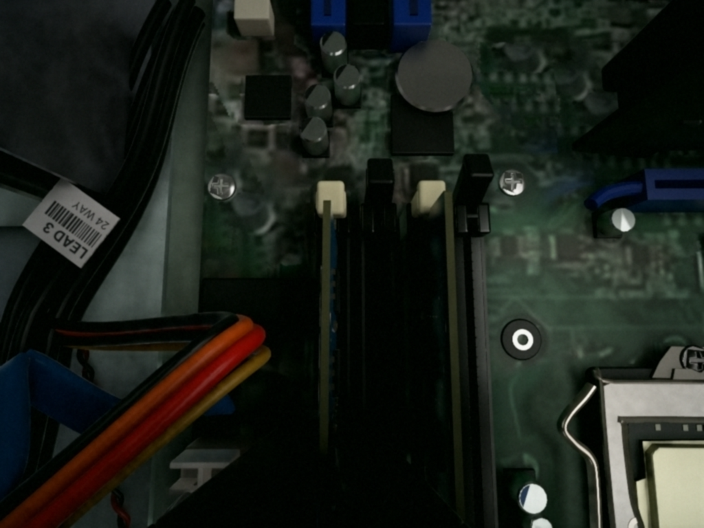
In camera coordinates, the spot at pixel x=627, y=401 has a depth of 8 cm.
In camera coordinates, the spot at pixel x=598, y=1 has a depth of 10 cm.
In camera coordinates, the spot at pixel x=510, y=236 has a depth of 9 cm.
